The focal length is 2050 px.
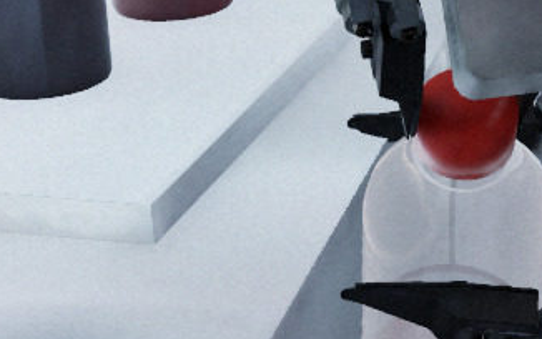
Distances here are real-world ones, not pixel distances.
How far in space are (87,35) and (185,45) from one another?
7.6 cm

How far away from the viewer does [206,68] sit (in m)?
1.013

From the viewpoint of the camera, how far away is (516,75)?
46.2cm

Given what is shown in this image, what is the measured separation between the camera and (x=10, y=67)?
981mm

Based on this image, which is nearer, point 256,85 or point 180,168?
point 180,168

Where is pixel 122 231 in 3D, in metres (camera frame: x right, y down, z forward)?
(-0.062, 0.026, 0.866)

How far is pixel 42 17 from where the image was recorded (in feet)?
3.187

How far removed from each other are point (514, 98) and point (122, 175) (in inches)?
12.22

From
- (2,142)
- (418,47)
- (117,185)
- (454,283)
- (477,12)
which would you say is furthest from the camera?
(2,142)

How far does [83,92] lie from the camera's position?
0.992m

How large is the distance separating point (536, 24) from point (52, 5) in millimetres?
535

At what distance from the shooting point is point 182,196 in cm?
88.7

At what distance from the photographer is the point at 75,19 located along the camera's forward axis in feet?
3.214

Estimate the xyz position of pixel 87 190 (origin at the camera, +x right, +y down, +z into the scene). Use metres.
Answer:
(-0.078, 0.009, 0.875)

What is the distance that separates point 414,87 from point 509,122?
38 millimetres

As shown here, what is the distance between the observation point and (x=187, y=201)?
2.930ft

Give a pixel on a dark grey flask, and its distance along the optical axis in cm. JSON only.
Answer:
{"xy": [7, 25], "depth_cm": 97.3}

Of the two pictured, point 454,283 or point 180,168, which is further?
point 180,168
